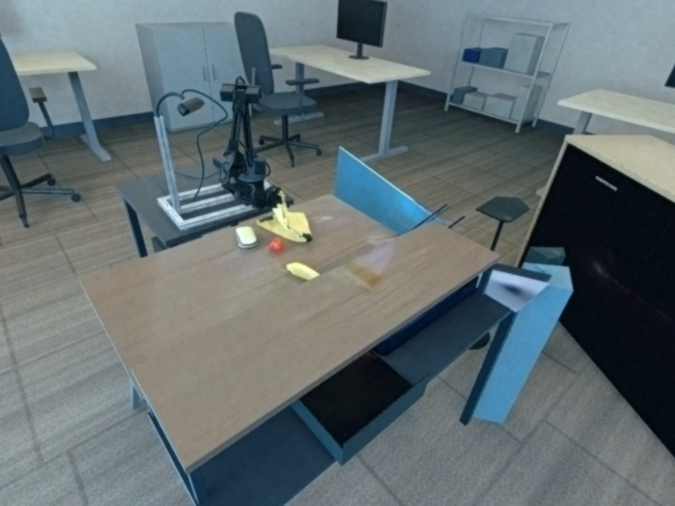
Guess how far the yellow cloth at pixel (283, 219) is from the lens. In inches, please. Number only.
44.0

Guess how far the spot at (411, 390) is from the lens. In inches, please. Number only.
28.1

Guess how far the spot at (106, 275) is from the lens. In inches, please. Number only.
38.4

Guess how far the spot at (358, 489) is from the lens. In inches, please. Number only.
51.1

